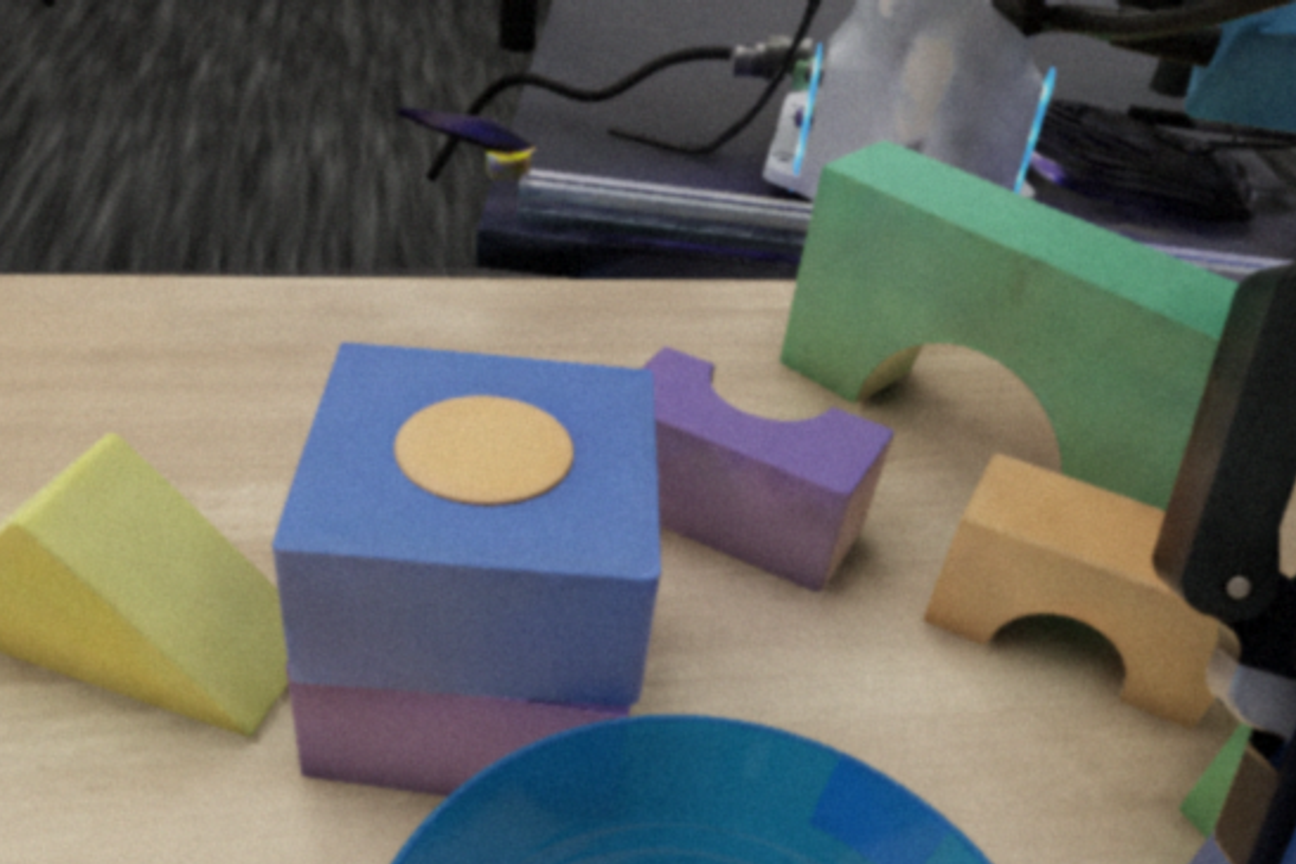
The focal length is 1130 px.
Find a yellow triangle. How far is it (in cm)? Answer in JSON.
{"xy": [105, 585], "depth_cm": 25.8}
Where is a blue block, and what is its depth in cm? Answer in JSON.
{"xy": [394, 611], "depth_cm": 22.5}
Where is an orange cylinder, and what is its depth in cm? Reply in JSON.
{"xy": [531, 446], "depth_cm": 24.4}
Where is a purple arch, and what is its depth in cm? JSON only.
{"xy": [804, 521], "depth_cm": 31.7}
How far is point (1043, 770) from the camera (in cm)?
28.9
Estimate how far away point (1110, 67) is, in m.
1.079
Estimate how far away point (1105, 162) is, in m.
0.806
